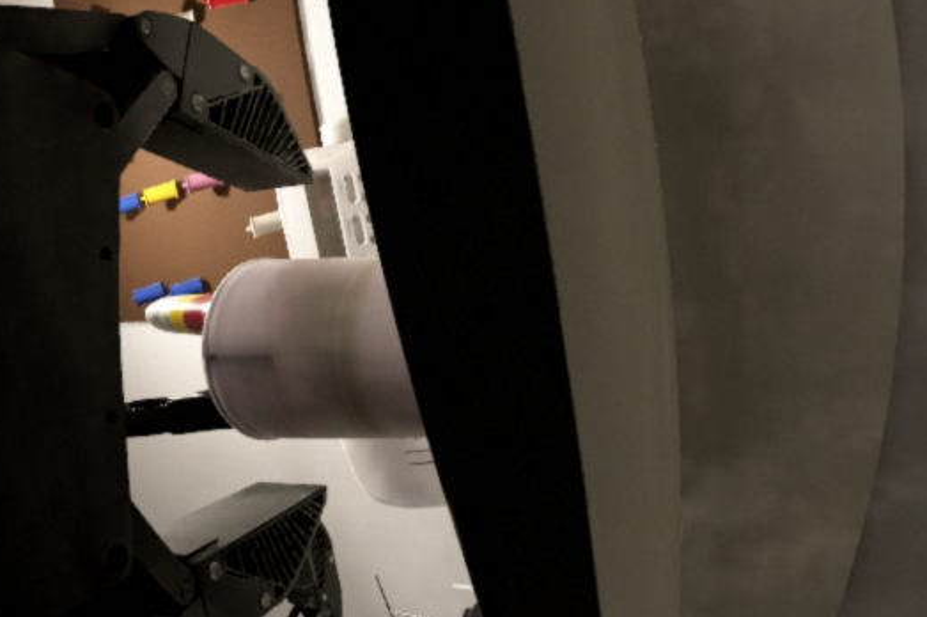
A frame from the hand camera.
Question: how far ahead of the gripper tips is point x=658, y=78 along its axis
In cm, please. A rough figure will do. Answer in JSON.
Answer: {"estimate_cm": 29}

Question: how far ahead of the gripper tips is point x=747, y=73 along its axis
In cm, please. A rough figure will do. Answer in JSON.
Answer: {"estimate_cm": 28}

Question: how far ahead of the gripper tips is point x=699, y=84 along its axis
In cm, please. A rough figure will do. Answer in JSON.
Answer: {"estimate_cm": 29}

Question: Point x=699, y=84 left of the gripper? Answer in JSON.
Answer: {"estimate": false}

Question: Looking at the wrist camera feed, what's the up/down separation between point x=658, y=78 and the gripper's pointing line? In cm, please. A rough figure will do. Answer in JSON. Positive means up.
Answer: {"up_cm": 23}

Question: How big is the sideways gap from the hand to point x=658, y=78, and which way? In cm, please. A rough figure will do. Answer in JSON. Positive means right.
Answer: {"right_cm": 17}

